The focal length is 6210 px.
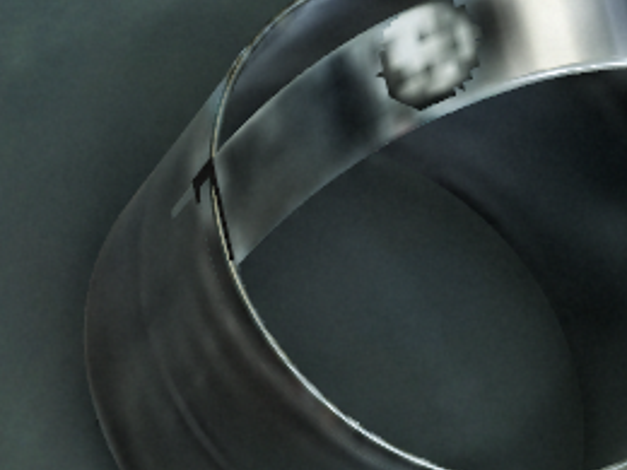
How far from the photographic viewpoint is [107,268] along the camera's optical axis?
607 mm

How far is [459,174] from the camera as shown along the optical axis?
63.2 cm

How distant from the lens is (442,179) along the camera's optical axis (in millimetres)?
633

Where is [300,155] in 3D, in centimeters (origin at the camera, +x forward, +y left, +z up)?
(56.9, 0.1, 0.7)

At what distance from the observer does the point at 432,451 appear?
62.0 cm

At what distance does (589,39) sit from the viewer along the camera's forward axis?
557 millimetres

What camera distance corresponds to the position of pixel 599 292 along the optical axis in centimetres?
62.4

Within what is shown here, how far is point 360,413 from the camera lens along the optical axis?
24.37 inches

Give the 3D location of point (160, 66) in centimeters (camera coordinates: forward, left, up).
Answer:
(63.0, 1.6, 1.7)

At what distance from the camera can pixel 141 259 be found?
1.957 ft

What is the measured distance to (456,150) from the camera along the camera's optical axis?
629mm
